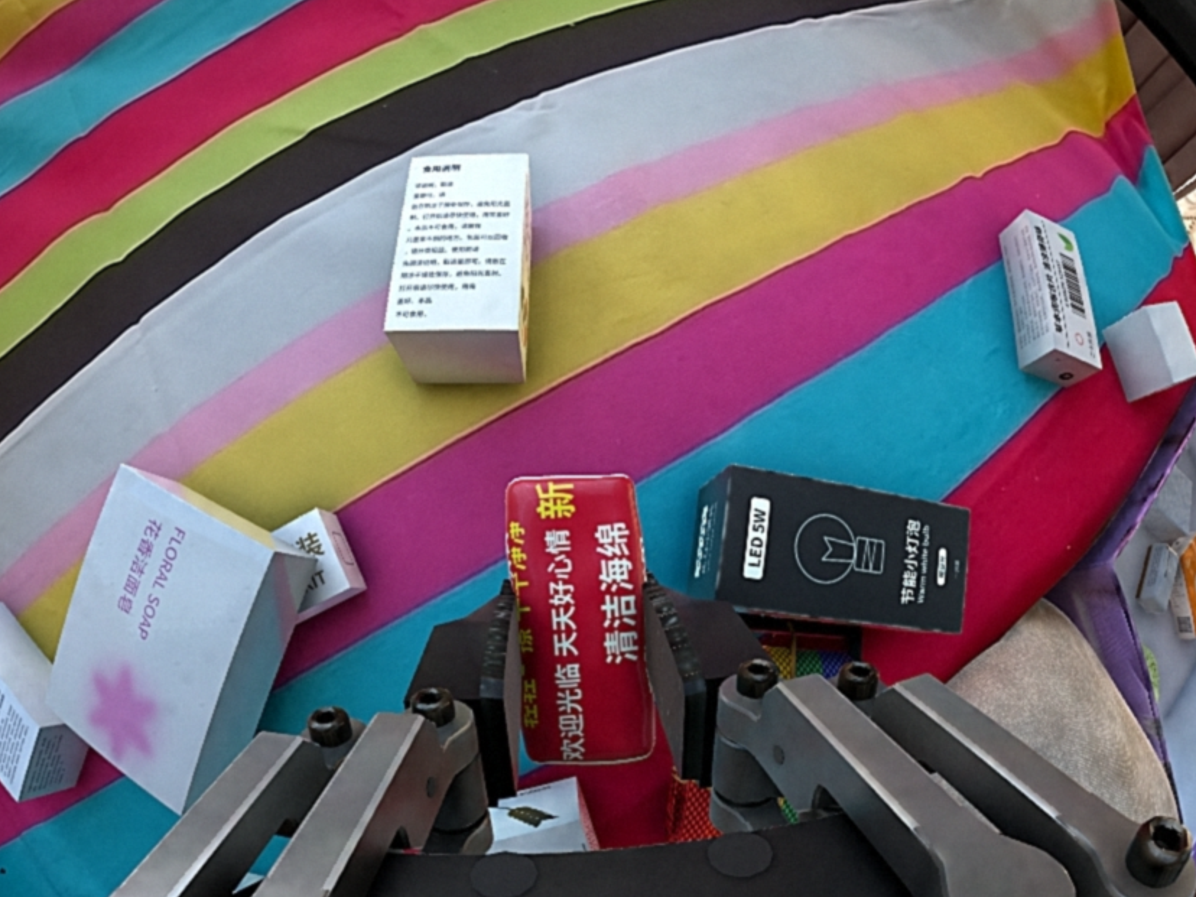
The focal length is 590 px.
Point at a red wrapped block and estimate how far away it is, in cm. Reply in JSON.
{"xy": [595, 678], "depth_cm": 11.1}
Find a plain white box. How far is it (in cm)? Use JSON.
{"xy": [1134, 344], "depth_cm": 17.5}
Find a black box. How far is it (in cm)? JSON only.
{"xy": [767, 571], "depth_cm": 15.0}
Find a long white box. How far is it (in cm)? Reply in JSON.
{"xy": [42, 747], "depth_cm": 15.6}
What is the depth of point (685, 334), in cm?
20.2
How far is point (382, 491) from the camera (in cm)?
19.8
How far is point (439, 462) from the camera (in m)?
0.199
